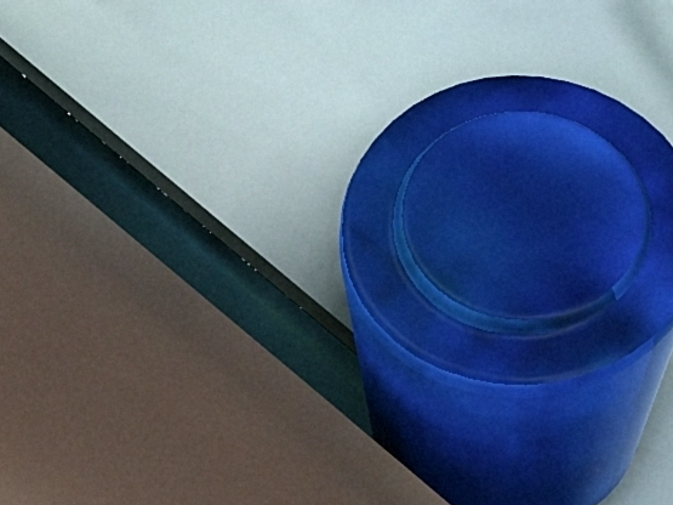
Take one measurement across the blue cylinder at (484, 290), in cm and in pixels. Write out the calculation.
Physical size: about 3.4 cm
Edges: (339, 237), (669, 359)
Size in pixels = sqrt((669 - 339)^2 + (359 - 237)^2) = 352 px
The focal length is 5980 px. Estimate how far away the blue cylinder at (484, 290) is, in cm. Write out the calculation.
Distance = focal length * physical size / size in pixels = 5980 * 3.4 / 352 = 57.8 cm
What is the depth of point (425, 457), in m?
0.59
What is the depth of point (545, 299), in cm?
57.3
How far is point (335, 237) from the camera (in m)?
0.62
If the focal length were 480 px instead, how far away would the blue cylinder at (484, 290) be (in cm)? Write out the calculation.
Distance = focal length * physical size / size in pixels = 480 * 3.4 / 352 = 4.6 cm
